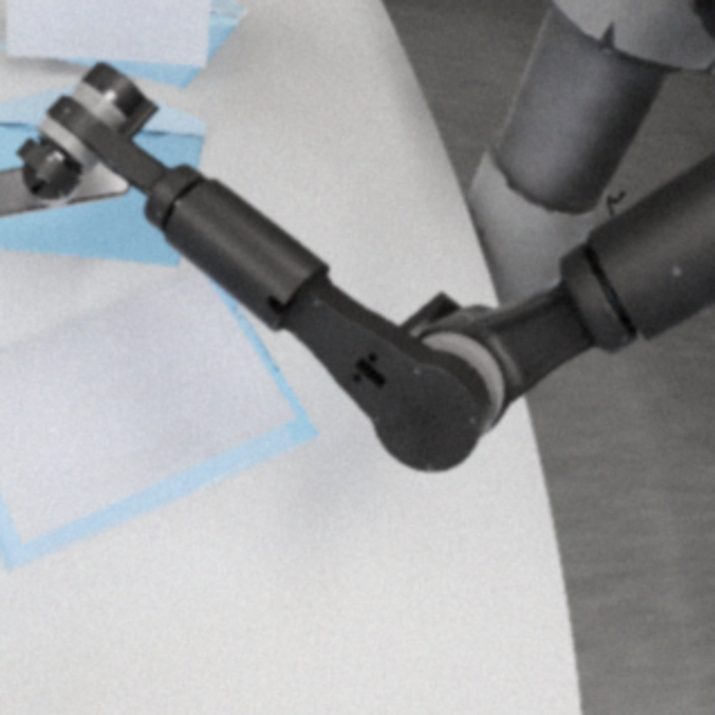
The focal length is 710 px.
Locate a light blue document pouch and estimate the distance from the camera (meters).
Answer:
[292, 438], 0.708 meters

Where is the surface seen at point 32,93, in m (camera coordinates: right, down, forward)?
(-0.463, -0.407, 0.927)

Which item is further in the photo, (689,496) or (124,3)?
(689,496)

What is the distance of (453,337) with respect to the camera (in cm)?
48.7

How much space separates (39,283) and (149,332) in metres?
0.152

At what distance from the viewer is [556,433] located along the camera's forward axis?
172.9 cm

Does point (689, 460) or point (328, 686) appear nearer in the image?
point (328, 686)

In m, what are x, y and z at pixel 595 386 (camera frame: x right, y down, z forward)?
(0.641, 0.069, 1.837)

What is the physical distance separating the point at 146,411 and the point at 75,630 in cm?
23.1

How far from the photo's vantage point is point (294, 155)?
0.941 m

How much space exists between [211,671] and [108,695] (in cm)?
9.4

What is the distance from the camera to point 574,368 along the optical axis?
1.853 metres

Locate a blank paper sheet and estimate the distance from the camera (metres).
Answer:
[77, 12], 0.883 metres

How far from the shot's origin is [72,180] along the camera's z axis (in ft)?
1.622

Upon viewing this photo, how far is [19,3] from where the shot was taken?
86.2 cm

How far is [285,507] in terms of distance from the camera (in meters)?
0.670

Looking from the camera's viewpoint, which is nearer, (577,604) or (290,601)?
(290,601)

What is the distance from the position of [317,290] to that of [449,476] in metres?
0.336

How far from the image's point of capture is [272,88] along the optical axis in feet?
3.342
